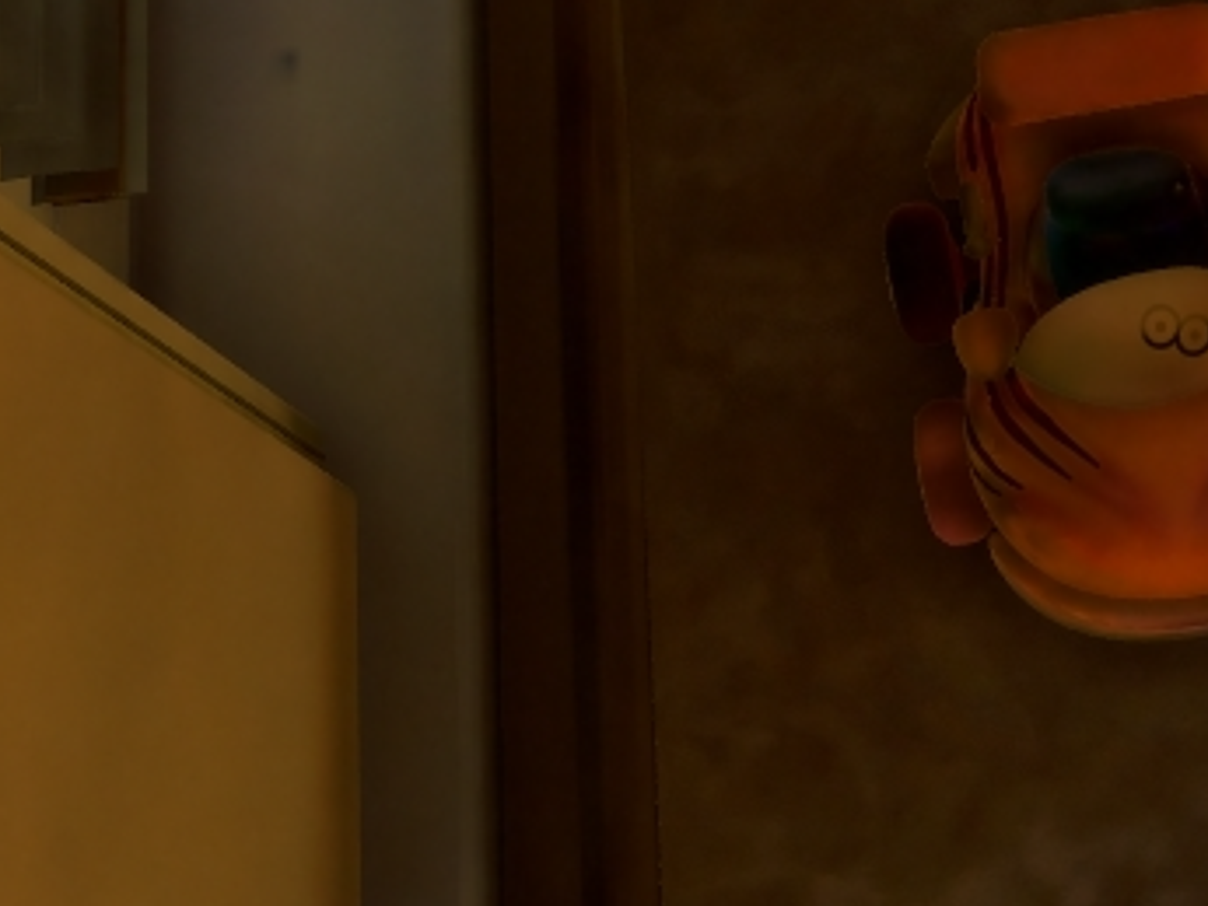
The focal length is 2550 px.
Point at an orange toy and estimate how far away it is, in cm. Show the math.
Pixel: (1094, 400)
Opposite edges: (1098, 18), (1195, 636)
Size in the image = √((1195 - 1098)² + (636 - 18)²) = 626 px
Actual size ≈ 12.1 cm
Distance = focal length × actual size / size in the image = 2550 × 12.1 / 626 = 49.3 cm
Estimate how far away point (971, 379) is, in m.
0.499
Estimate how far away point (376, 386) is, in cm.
62.2
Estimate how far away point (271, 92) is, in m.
0.644
